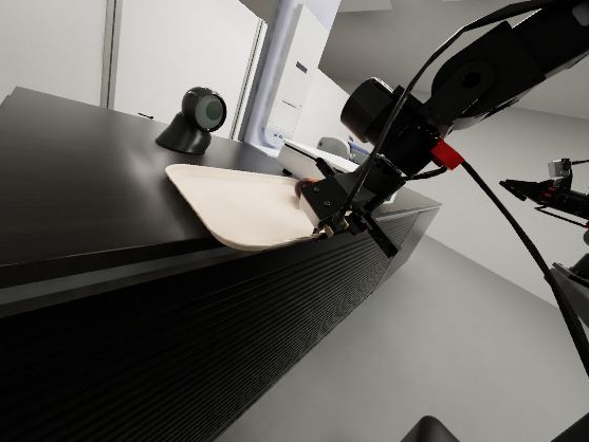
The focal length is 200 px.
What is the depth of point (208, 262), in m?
0.262
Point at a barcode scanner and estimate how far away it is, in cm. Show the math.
Position in the image: (198, 128)
Endpoints: (176, 152), (215, 92)
Size in the image = √((215 - 176)² + (152 - 92)²) = 72 px
True size ≈ 16.2 cm
Depth = focal length · true size / size in the image = 200 · 16.2 / 72 = 45.0 cm
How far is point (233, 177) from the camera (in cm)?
42.6
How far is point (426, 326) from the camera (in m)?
1.679
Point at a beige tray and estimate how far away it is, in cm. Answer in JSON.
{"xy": [228, 205], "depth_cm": 31.5}
